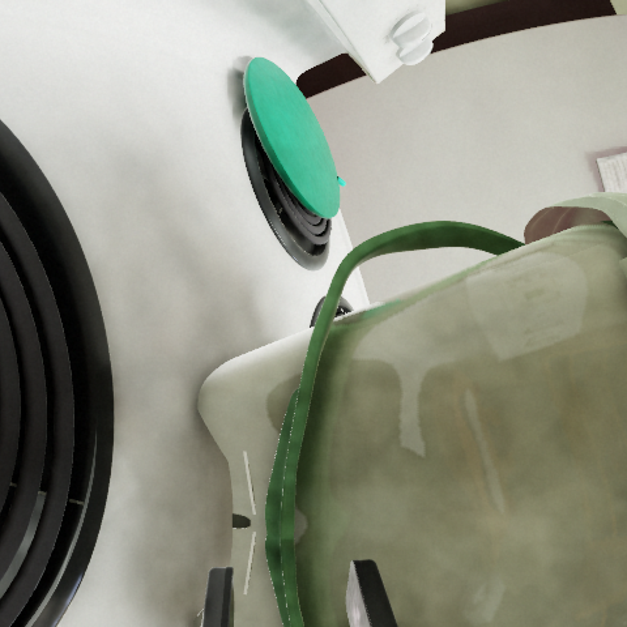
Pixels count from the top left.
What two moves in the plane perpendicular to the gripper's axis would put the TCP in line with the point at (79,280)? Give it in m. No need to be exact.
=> Depth aside, aligning with the point at (79,280) needs a move of 0.09 metres to the left and 0.08 metres up.
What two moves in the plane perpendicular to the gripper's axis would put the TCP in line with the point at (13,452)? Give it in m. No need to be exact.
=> Depth aside, aligning with the point at (13,452) needs a move of 0.09 metres to the left and 0.03 metres up.
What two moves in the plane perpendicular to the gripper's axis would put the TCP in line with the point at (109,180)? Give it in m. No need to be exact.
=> Depth aside, aligning with the point at (109,180) needs a move of 0.09 metres to the left and 0.13 metres up.
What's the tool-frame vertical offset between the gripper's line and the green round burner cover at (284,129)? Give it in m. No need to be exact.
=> The gripper's vertical error to the green round burner cover at (284,129), expressed in its own frame, is 0.20 metres up.
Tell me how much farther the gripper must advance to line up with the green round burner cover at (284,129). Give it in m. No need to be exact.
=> The approach-axis offset between the TCP and the green round burner cover at (284,129) is 0.30 metres.
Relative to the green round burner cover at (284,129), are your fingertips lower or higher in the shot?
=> The fingertips are lower in the shot.
